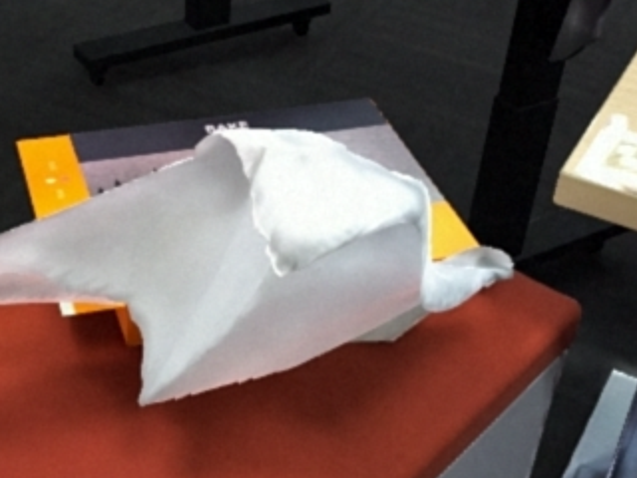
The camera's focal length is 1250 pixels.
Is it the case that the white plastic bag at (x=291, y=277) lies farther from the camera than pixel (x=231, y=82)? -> No.
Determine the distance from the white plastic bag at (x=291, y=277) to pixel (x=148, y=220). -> About 12.2 cm, straight-line.
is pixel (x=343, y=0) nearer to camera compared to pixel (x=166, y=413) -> No.
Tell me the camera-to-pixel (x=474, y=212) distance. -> Its depth is about 187.4 cm.
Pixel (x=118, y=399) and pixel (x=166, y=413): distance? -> approx 3.8 cm
